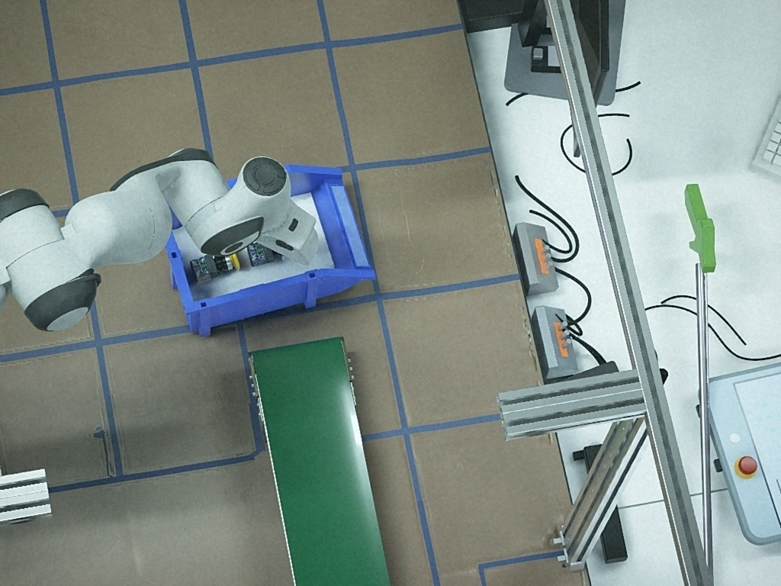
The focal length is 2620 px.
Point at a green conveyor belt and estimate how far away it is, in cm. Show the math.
Location: (319, 462)
Edge pixels: (273, 476), (365, 460)
Apparent size = sqrt((365 - 273)^2 + (476 - 460)^2) = 93 px
Physical size ≈ 15.3 cm
Distance = focal length * physical size / apparent size = 2620 * 15.3 / 93 = 431.0 cm
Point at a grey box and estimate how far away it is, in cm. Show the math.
Location: (545, 329)
Edge pixels: (546, 306), (562, 376)
Apparent size = sqrt((562 - 546)^2 + (376 - 306)^2) = 72 px
Physical size ≈ 12.4 cm
Distance = focal length * physical size / apparent size = 2620 * 12.4 / 72 = 451.2 cm
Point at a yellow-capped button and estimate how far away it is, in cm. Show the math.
Location: (200, 265)
Edge pixels: (193, 272), (237, 257)
Apparent size = sqrt((237 - 193)^2 + (272 - 257)^2) = 46 px
Physical size ≈ 7.8 cm
Distance = focal length * physical size / apparent size = 2620 * 7.8 / 46 = 444.3 cm
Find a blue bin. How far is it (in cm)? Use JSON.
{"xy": [353, 246], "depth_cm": 442.4}
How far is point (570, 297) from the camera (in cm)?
456.5
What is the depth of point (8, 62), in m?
4.57
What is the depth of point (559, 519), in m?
4.35
